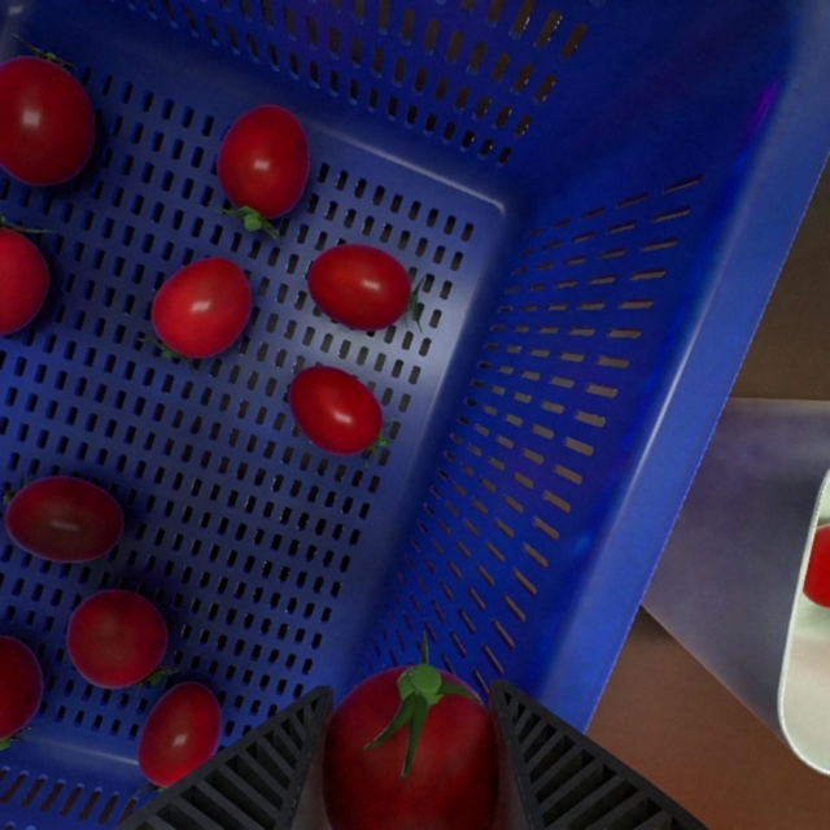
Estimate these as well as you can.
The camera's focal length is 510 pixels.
Q1. side-to-side offset of the blue basket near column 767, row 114 from fingertips
Measure in millimeters. Return JSON. Count left as positive.
A1. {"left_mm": -72}

Q2. Robot, how far forward along the gripper's axis is the blue basket from your fingertips (millimeters)? Return JSON.
A2. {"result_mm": 17}

Q3. In the eye-in-hand camera, how far vertically is the blue basket from the gripper's approach line (millimeters)? Return JSON. Positive means down.
A3. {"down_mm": -122}

